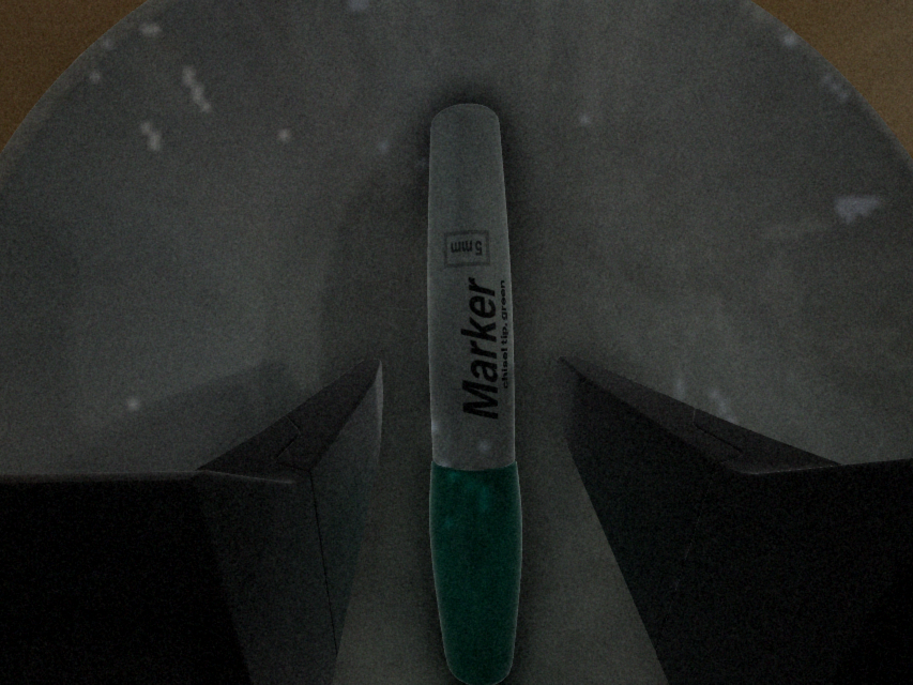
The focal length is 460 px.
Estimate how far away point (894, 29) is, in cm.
15.7
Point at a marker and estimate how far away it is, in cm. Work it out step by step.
Position in the image: (482, 437)
Opposite edges: (465, 103), (473, 469)
Size in the image = √((473 − 465)² + (469 − 103)²) = 366 px
True size ≈ 8.3 cm
Depth = focal length × true size / size in the image = 460 × 8.3 / 366 = 10.4 cm
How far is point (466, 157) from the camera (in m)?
0.103
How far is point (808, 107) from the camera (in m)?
0.083
